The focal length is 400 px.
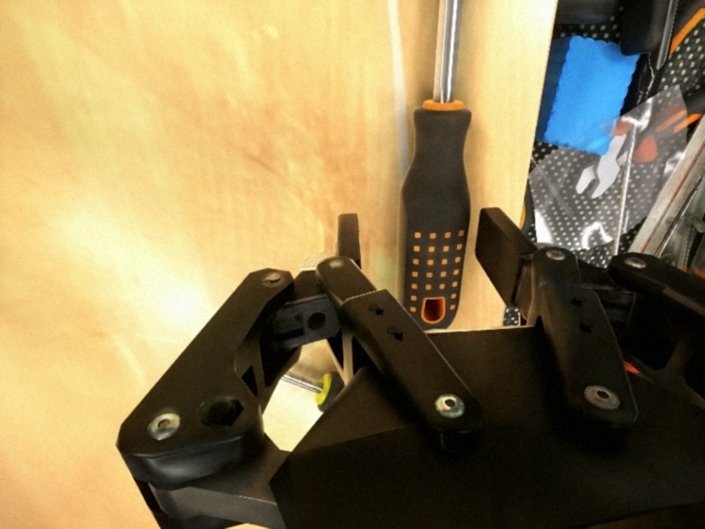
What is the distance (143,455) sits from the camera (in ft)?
0.22

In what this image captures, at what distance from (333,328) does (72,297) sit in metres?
0.17

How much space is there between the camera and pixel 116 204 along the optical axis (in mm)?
188

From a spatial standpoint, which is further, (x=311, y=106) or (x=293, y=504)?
(x=311, y=106)

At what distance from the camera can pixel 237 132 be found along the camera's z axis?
0.566 ft

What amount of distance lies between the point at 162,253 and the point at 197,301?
0.03 m

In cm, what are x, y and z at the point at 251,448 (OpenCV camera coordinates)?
(-1.8, 3.3, 7.1)

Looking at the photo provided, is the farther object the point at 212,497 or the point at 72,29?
the point at 72,29

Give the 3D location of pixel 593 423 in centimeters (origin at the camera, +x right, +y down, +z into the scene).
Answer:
(3.9, 2.6, 6.5)

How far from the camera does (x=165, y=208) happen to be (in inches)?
7.44

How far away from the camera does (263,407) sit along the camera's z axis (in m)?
0.10

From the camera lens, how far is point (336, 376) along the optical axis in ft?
0.73

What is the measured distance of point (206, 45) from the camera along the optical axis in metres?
0.16

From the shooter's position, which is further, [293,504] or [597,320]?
[597,320]

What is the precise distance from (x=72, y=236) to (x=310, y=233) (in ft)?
0.38

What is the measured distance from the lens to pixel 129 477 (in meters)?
0.29

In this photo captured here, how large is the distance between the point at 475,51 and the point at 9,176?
0.683 ft

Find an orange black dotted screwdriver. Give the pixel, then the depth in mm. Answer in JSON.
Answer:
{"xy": [431, 196], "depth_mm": 158}
